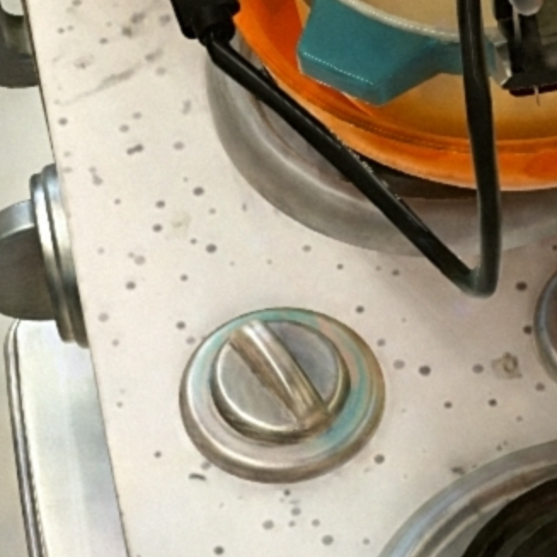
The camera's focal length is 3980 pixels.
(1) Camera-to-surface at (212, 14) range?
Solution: 813mm
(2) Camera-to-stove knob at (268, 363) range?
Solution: 1027mm
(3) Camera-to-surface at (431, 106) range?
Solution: 1031mm
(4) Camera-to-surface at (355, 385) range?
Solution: 1039mm
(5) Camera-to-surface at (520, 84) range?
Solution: 907mm
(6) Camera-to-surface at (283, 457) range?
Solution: 1027mm
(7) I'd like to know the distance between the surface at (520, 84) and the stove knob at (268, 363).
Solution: 149mm
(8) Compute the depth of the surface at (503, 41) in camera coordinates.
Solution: 905mm
